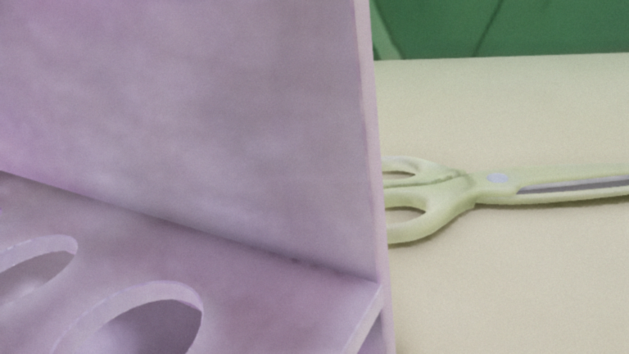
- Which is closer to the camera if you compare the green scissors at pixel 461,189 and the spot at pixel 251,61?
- The spot at pixel 251,61
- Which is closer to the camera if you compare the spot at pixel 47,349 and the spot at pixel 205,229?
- The spot at pixel 47,349
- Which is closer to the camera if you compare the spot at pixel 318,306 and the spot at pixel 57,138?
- The spot at pixel 318,306
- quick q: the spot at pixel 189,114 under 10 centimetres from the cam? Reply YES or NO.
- YES
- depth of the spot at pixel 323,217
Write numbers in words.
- Seven centimetres
